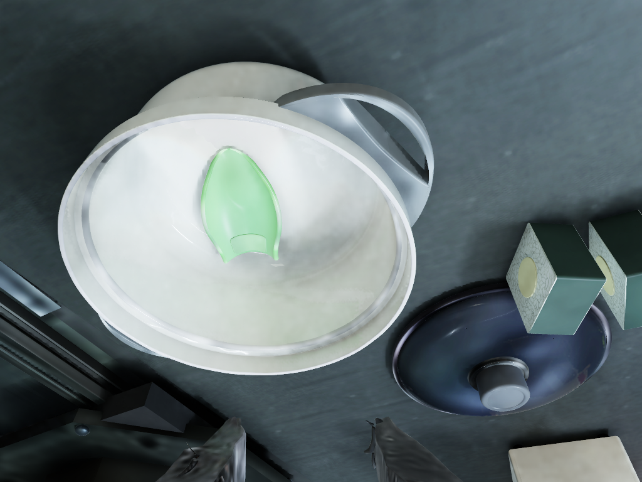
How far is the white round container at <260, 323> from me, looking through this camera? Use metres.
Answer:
0.211 m
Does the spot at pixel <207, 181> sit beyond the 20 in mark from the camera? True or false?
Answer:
False
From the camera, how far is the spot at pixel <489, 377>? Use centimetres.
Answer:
25.8 cm
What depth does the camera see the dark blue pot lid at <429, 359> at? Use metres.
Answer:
0.264 m
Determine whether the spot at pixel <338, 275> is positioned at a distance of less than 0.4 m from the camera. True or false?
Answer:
True
